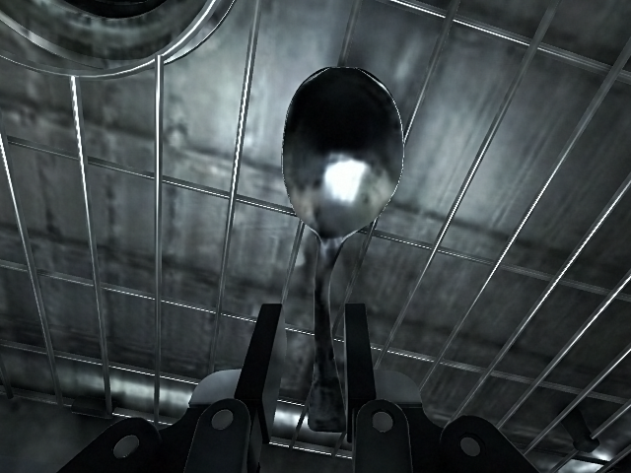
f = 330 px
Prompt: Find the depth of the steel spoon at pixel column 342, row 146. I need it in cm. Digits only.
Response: 11.0

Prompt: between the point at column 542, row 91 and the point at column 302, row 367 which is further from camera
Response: point at column 302, row 367

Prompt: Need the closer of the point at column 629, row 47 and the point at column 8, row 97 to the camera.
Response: point at column 629, row 47

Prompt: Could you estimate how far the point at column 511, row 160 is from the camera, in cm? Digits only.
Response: 13.3

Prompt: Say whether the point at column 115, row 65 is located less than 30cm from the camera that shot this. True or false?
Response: True

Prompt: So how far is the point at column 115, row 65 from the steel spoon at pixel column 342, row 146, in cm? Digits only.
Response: 10.0

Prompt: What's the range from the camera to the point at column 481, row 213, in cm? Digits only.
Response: 14.5

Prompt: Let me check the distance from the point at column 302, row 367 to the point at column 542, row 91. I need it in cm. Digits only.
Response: 17.6

